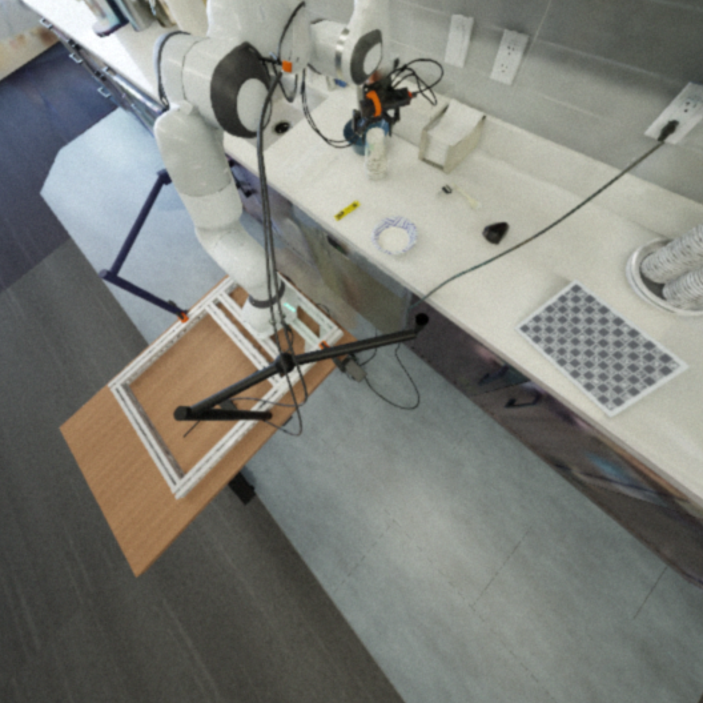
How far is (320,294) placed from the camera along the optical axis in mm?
1832

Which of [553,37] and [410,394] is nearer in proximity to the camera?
[553,37]

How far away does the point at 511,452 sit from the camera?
59.35 inches

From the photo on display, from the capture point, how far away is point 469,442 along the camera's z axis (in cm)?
153.8

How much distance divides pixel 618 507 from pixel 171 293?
2760 mm

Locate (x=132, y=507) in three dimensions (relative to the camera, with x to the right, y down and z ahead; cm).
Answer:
(-71.9, 49.7, 92.0)

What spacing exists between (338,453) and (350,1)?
6.431 ft

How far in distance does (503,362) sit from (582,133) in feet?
2.282

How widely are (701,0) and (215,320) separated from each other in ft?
4.712

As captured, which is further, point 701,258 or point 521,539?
point 521,539

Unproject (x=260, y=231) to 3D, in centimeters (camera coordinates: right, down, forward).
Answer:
(-72.5, -97.1, 201.5)

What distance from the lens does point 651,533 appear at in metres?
1.138

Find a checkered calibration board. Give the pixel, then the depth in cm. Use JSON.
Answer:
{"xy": [594, 349], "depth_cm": 72.4}

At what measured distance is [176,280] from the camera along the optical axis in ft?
6.553

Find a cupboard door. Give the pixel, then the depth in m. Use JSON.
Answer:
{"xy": [694, 537], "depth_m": 0.913}

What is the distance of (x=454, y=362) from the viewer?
1.230m

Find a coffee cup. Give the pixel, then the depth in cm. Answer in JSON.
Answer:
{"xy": [373, 163], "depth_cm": 89.3}

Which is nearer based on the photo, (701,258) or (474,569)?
(701,258)

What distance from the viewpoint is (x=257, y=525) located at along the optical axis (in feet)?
5.156

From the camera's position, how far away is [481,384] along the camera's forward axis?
103.5cm
